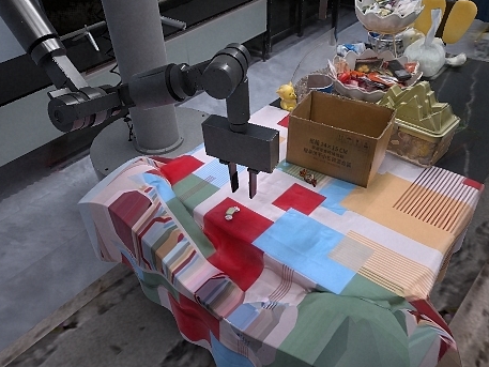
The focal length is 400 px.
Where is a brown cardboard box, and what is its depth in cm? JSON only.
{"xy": [342, 140], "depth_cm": 97.4}
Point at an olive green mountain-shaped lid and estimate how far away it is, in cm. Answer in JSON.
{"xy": [423, 103], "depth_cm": 101.8}
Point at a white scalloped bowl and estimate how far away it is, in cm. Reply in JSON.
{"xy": [395, 19], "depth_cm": 115.4}
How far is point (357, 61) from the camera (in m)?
1.326
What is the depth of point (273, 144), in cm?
80.1
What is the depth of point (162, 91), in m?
0.745
